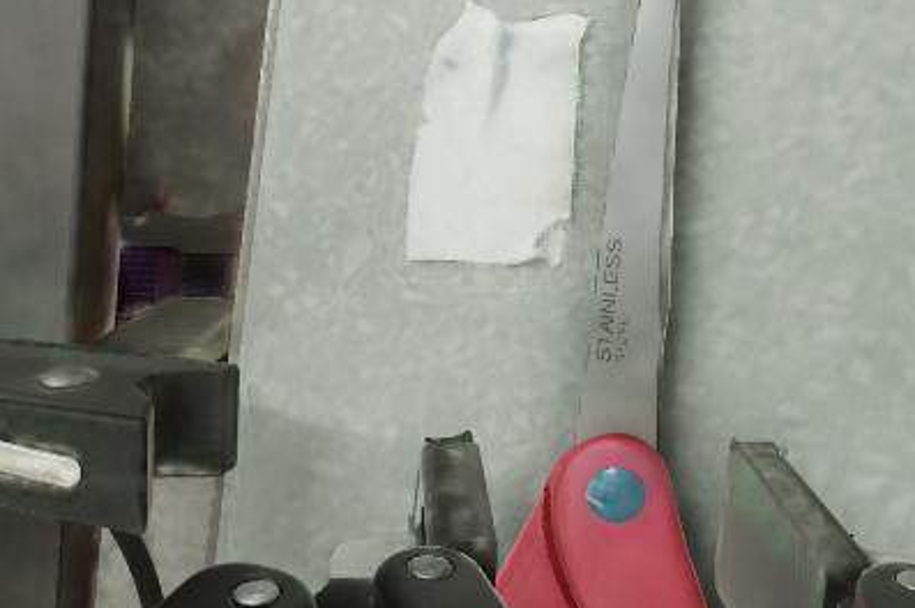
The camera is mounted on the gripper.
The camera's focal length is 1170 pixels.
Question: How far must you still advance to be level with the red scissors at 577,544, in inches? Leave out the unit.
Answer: 0.6

